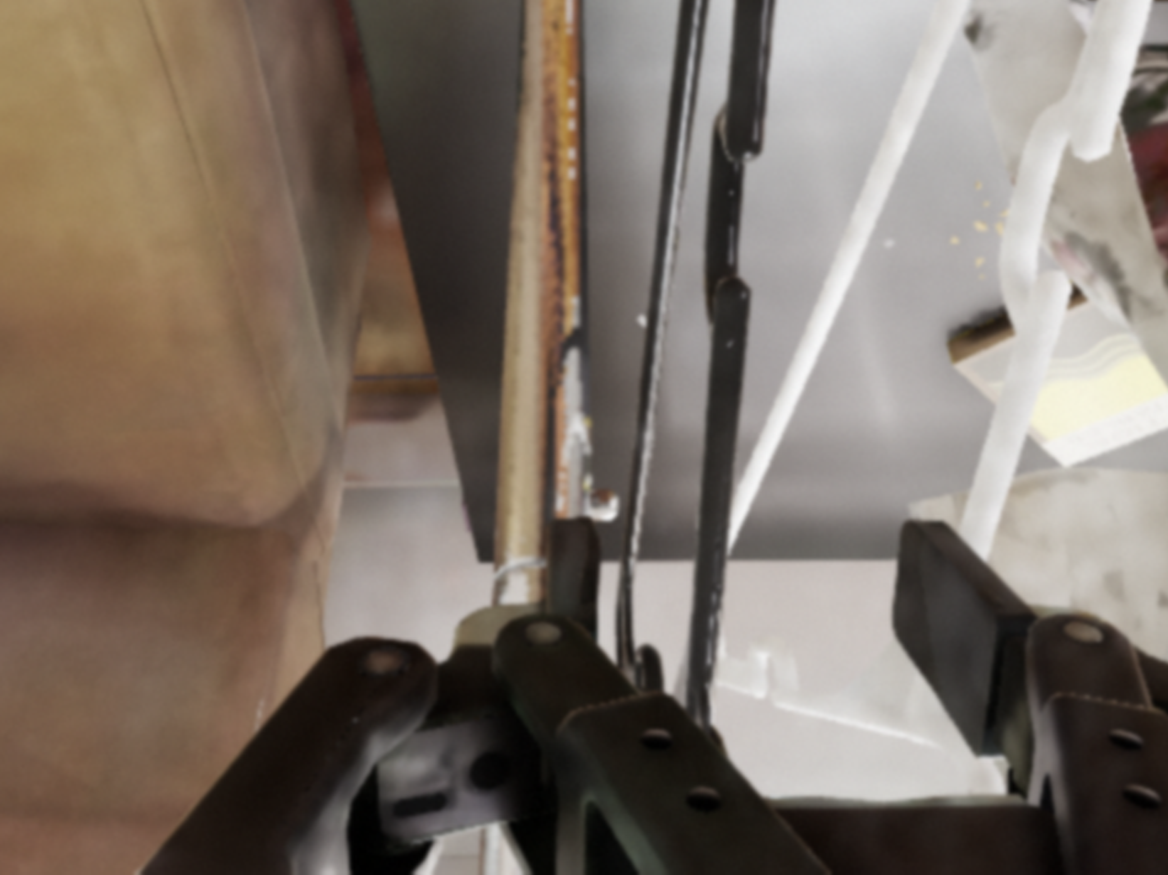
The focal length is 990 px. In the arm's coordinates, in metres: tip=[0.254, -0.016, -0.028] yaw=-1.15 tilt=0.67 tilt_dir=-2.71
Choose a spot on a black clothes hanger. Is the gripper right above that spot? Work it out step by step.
Black clothes hanger: at (726, 333)
Going straight down, the gripper lands at: (727, 424)
Gap right in the image ≈ -0.002 m
Gap up in the image ≈ 0.017 m
Image right, in the arm's axes = (cos(yaw), sin(yaw)) = (cos(-1.15), sin(-1.15)) = (0.408, -0.913)
Image up, in the arm's axes = (-sin(yaw), cos(yaw)) = (0.913, 0.408)
Move = gap right · image right + gap up · image up = -0.002 · (0.408, -0.913) + 0.017 · (0.913, 0.408) = (0.015, 0.009) m
Target = tip + move = (0.254, -0.016) + (0.015, 0.009) = (0.269, -0.007) m
Distance to move = √(0.015² + 0.009²) = 0.017 m
Lined up (within 0.02 m)? 0.017 < 0.02, so yes
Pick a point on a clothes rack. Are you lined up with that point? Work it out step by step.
Clothes rack: at (561, 389)
Going straight down, the gripper lands at: (727, 424)
Gap right in the image ≈ -0.031 m
Gap up in the image ≈ -0.062 m (as if seen from straight overhead; perspective puts the point's pixel above the landing spot)
Image right, in the arm's axes = (cos(yaw), sin(yaw)) = (cos(-1.15), sin(-1.15)) = (0.408, -0.913)
Image up, in the arm's axes = (-sin(yaw), cos(yaw)) = (0.913, 0.408)
Move = gap right · image right + gap up · image up = -0.031 · (0.408, -0.913) + (-0.062) · (0.913, 0.408) = (-0.069, 0.003) m
Target = tip + move = (0.254, -0.016) + (-0.069, 0.003) = (0.185, -0.013) m
Distance to move = √((-0.069)² + 0.003²) = 0.069 m
Lined up (within 0.02 m)? 0.069 ≥ 0.02, so no
